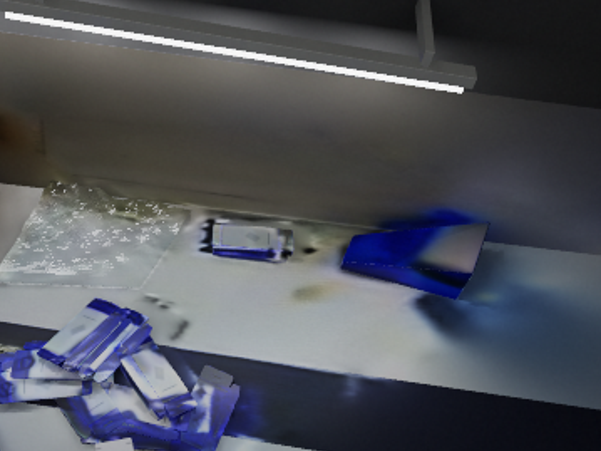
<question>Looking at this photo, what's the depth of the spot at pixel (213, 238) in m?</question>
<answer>2.24</answer>
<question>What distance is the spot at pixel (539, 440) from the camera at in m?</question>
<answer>2.08</answer>
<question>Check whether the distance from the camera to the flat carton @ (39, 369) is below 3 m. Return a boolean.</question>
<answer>True</answer>
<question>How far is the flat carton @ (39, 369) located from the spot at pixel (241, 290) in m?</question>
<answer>0.57</answer>
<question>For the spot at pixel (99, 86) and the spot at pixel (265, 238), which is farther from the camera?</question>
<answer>spot at pixel (265, 238)</answer>
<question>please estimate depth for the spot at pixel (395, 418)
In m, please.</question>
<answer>2.04</answer>
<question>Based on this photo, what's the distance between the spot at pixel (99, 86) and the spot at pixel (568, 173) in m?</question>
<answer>1.26</answer>
